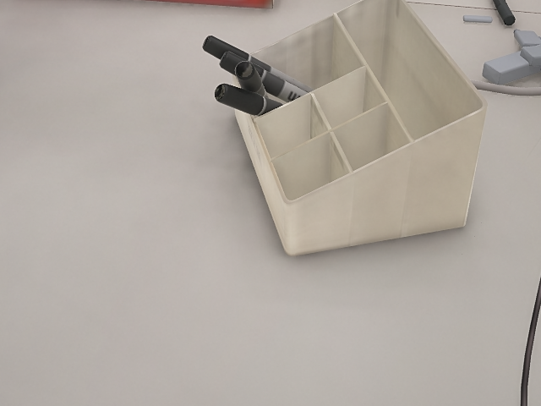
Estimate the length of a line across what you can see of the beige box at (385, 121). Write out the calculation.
Physical size ≈ 20.2 cm
Edges: (254, 169), (476, 88)
Size in pixels = sqrt((476 - 254)^2 + (169 - 88)^2) = 236 px
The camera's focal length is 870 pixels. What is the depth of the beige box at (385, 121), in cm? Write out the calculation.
Depth = focal length * physical size / size in pixels = 870 * 20.2 / 236 = 74.5 cm
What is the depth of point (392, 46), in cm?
85.5
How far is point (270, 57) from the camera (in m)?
0.846
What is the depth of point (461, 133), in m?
0.674
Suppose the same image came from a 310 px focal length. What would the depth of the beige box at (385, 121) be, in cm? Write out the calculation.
Depth = focal length * physical size / size in pixels = 310 * 20.2 / 236 = 26.5 cm
